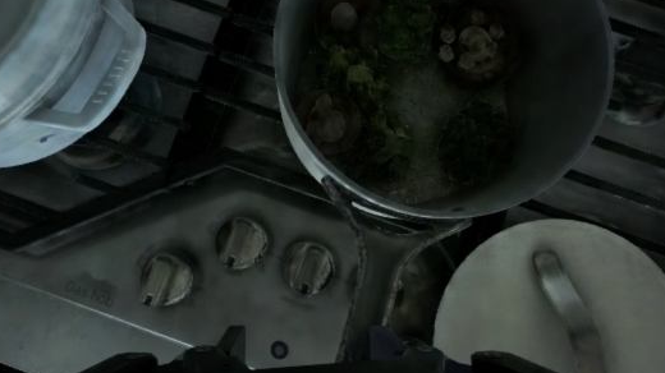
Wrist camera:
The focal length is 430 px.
Quick one: lateral offset from the jaws to the spot at (x=10, y=179)? 27.8 cm left
How should the TCP move, along its own three axes, to reach the hob grate at pixel (x=137, y=194)? 13.4 cm left, 7.7 cm up, 16.6 cm forward
Gripper needs to go left or right to reach the light blue lidded pot at pixel (x=101, y=86)? left
Left or right: where is the mushroom at pixel (x=477, y=30) relative to the jaws? right
